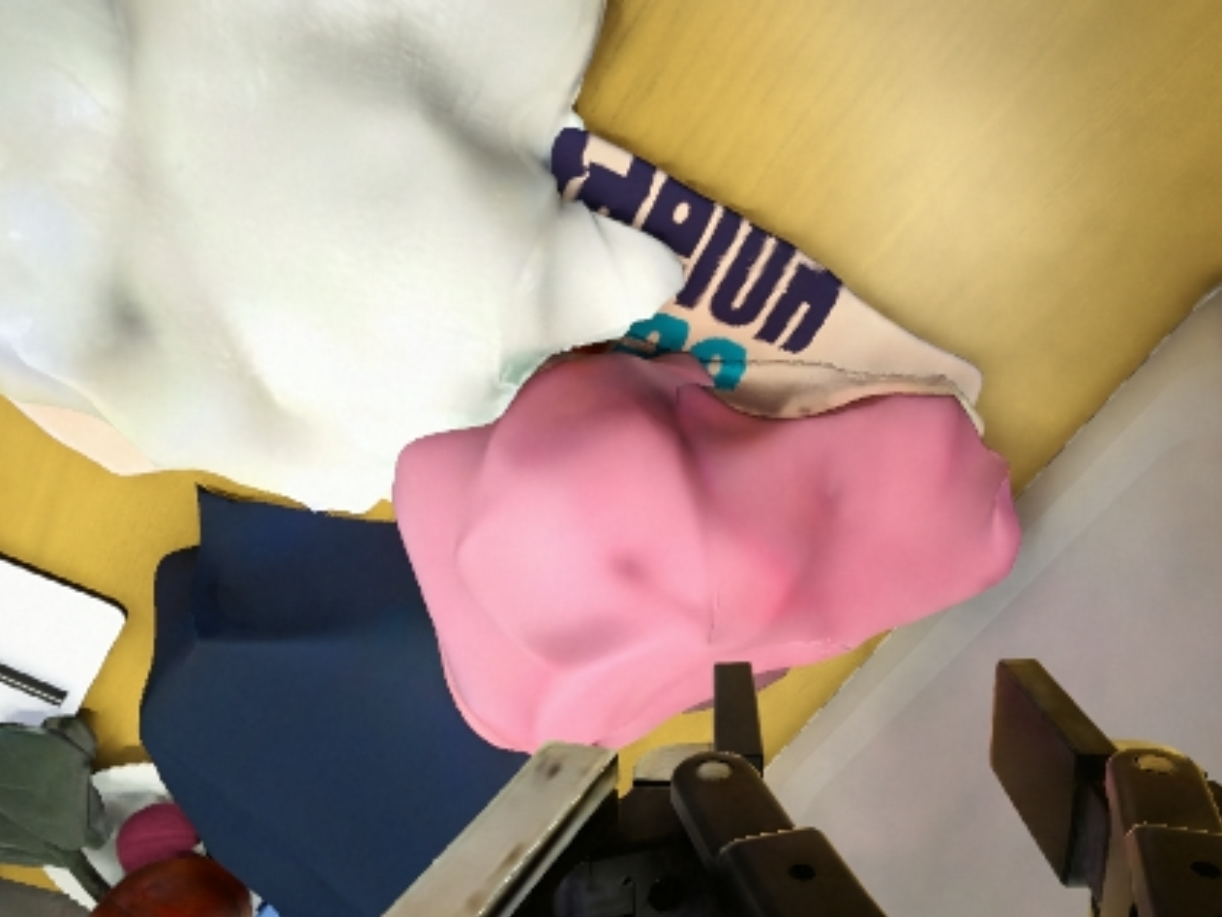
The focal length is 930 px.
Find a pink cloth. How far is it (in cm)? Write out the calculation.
Pixel: (608, 619)
Edges: (432, 619), (960, 401)
Apparent size = sqrt((960 - 432)^2 + (619 - 401)^2) = 571 px
Real size: about 21.1 cm
Distance from the camera = focal length * real size / apparent size = 930 * 21.1 / 571 = 34.4 cm
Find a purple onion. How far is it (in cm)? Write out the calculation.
Pixel: (137, 834)
Edges: (147, 807), (161, 861)
Apparent size = sqrt((161 - 147)^2 + (861 - 807)^2) = 56 px
Real size: about 3.1 cm
Distance from the camera = focal length * real size / apparent size = 930 * 3.1 / 56 = 51.5 cm
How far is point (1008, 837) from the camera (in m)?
0.344
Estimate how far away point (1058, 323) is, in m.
0.350
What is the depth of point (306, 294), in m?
0.289
